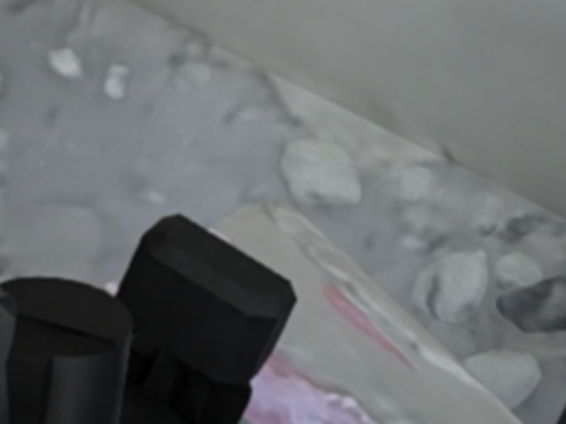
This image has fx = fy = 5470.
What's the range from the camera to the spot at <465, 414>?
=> 2.23 m
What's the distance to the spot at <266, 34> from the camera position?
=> 2.43 m
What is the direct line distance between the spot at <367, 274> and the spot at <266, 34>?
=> 0.18 m
